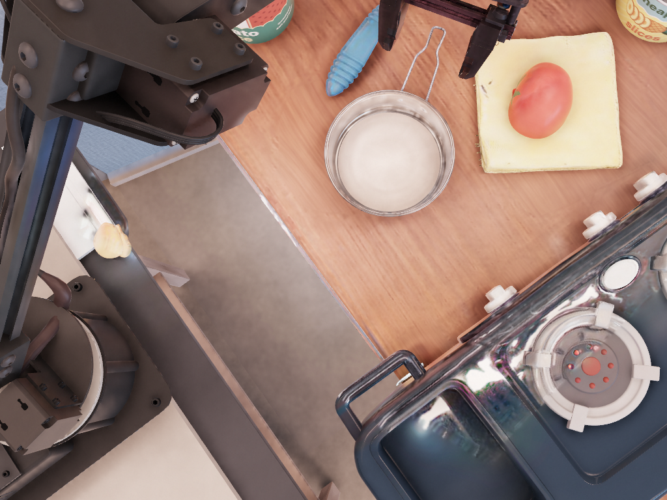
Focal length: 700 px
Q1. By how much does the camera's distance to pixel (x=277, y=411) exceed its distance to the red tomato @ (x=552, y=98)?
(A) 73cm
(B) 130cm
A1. A

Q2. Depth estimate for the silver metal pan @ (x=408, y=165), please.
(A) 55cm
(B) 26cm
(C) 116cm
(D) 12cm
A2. A

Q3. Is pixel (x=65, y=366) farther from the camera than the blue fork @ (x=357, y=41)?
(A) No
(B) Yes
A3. A

